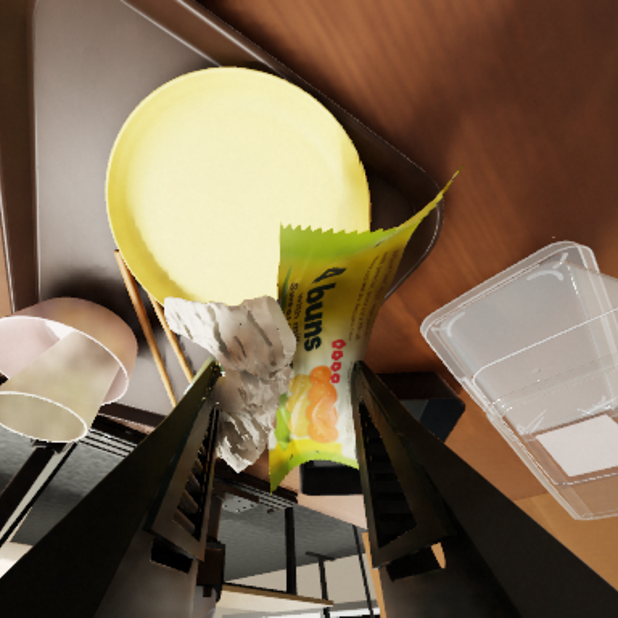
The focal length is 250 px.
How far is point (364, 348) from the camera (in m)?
0.10
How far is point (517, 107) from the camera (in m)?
0.16
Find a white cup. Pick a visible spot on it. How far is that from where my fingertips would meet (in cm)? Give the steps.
Where the fingertips would meet: pixel (284, 375), depth ≈ 10.6 cm
White cup: pixel (86, 375), depth ≈ 21.6 cm
Forward = object depth − fingertip depth = 21.6 − 10.6 = 11.0 cm
Right of the fingertips ≈ -16.8 cm
Down from the fingertips ≈ 3.1 cm
Straight-line distance = √(forward² + right² + down²) = √(11.0² + (-16.8)² + 3.1²) = 20.3 cm
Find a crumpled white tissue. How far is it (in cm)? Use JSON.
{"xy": [253, 343], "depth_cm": 7.3}
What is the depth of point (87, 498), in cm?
4.9
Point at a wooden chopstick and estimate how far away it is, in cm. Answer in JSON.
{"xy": [137, 304], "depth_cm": 23.4}
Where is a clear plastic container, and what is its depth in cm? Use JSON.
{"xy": [596, 446], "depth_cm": 31.7}
